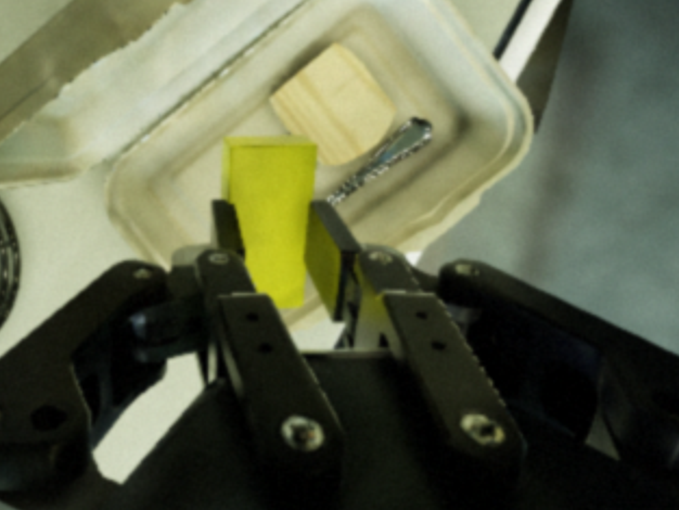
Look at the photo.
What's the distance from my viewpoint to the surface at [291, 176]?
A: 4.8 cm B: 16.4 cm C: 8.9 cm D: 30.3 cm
B
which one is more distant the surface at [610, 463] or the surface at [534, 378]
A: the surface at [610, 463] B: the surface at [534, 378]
B
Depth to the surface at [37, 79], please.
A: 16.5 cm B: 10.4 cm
A
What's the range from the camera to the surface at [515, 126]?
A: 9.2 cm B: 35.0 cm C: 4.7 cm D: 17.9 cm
B
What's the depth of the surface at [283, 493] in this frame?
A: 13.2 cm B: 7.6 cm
B
